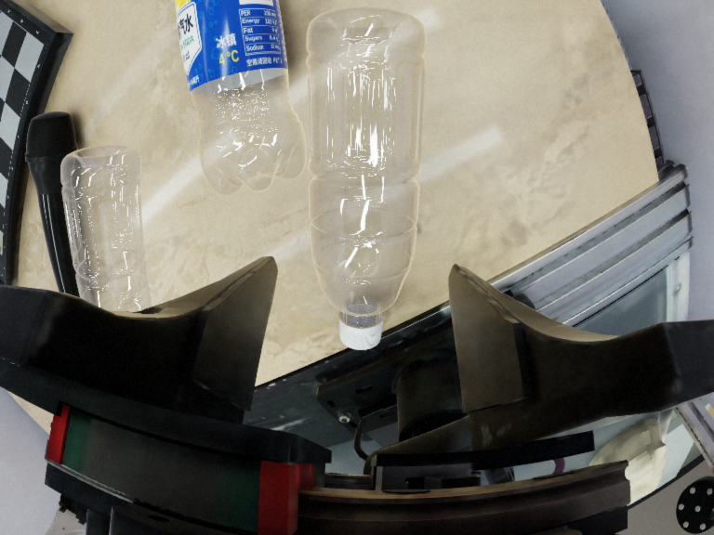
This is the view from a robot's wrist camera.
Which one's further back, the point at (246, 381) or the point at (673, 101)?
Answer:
point at (673, 101)
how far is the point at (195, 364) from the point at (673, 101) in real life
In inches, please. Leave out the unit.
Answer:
14.2
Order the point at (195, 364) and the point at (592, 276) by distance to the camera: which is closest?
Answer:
point at (195, 364)
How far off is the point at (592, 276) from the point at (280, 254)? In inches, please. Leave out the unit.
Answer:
10.6
